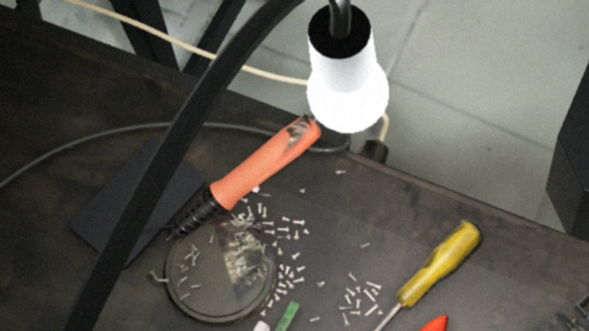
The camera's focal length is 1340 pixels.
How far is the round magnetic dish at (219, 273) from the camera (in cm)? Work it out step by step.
Actual span ≈ 10.5 cm
Opposite edges: (177, 307), (263, 238)
Span in pixels = sqrt((263 - 177)^2 + (307 - 238)^2) = 110 px
Distance from the camera = focal length * actual span / span in pixels = 1340 * 10.5 / 110 = 127.9 cm
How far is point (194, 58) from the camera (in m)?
2.05
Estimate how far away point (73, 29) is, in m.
2.21
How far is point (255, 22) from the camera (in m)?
0.50
